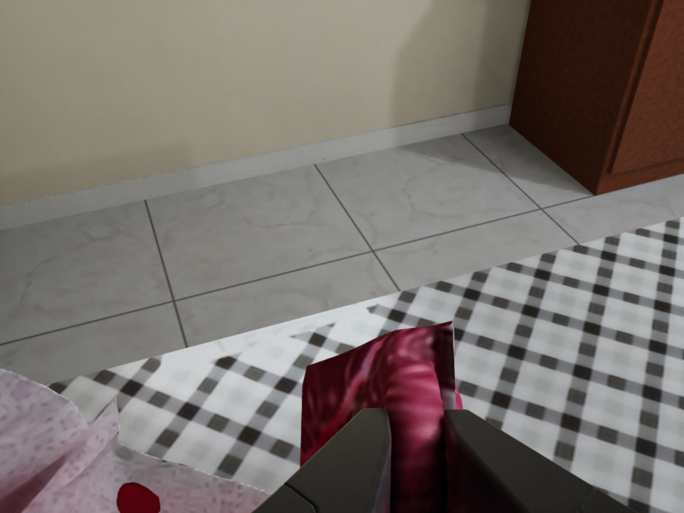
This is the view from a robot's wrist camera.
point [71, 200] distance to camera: 179.6 cm
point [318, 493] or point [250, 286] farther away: point [250, 286]
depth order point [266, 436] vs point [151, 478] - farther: point [266, 436]
